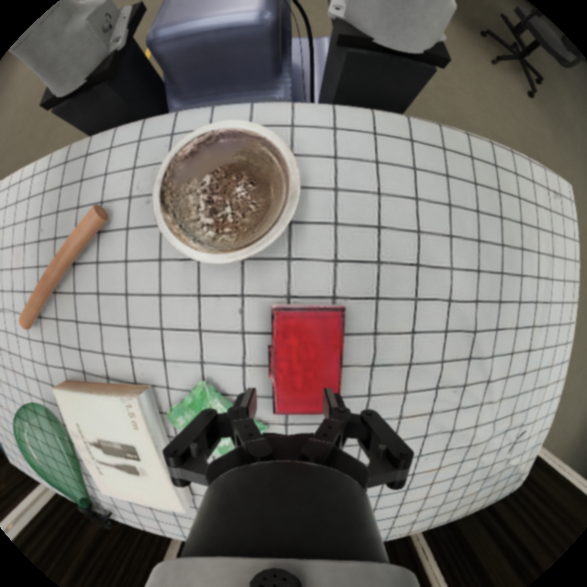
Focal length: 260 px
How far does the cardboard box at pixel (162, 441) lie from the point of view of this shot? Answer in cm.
26.1 centimetres
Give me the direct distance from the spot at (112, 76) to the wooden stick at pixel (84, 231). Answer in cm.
26.1 centimetres
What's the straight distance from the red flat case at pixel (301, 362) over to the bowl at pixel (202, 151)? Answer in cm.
23.5 centimetres
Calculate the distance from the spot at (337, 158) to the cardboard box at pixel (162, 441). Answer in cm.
39.6 centimetres
